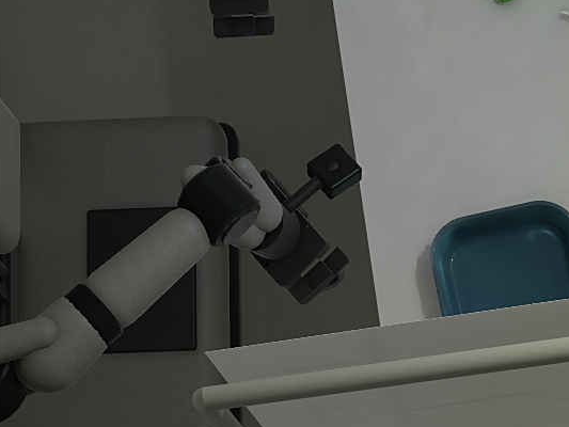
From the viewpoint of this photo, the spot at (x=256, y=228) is 289 centimeters away.
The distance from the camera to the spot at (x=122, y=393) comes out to 391 centimeters.
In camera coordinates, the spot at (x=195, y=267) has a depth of 394 centimeters.
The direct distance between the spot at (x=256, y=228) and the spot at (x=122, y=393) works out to 106 centimeters.
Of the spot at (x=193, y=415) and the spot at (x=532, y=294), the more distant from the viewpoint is the spot at (x=193, y=415).
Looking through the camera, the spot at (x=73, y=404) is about 392 centimeters away.
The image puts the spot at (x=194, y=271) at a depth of 393 centimeters.
